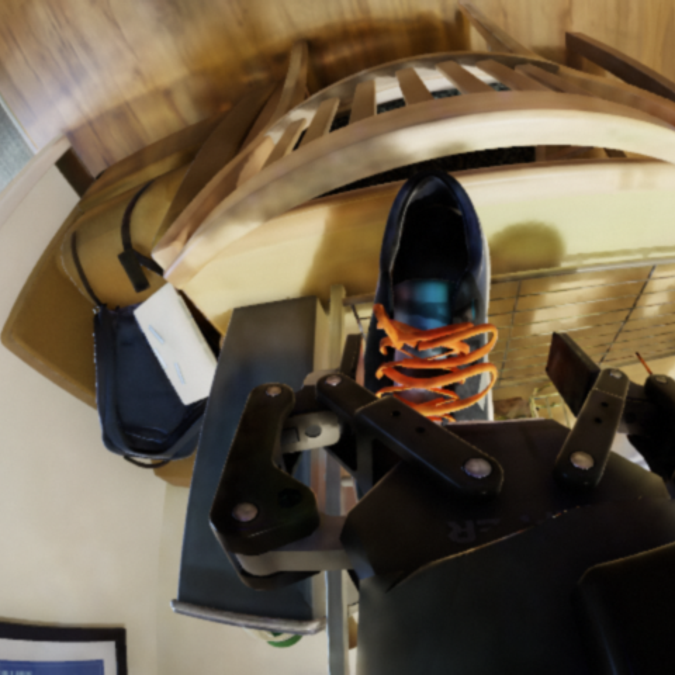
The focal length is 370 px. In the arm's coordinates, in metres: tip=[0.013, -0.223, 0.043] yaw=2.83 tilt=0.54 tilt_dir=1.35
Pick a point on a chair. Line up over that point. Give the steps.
Chair: pixel (558, 108)
Going straight down, the gripper lands at: (421, 179)
Error right in the picture ≈ 0.070 m
Error up in the picture ≈ 0.078 m
Picture right, in the arm's axes = (cos(yaw), sin(yaw)) = (cos(2.83), sin(2.83)) = (-0.952, 0.307)
Picture up, in the arm's axes = (-sin(yaw), cos(yaw)) = (-0.307, -0.952)
Move = error right * picture right + error up * picture up = 0.070 * (-0.952, 0.307) + 0.078 * (-0.307, -0.952) = (-0.091, -0.053) m
New position = tip + move = (0.013, -0.223) + (-0.091, -0.053) = (-0.078, -0.276) m
Distance to move = sqrt((-0.091)^2 + (-0.053)^2) = 0.105 m
Lined up before the move (within 0.02 m)? 0.105 >= 0.02, so no
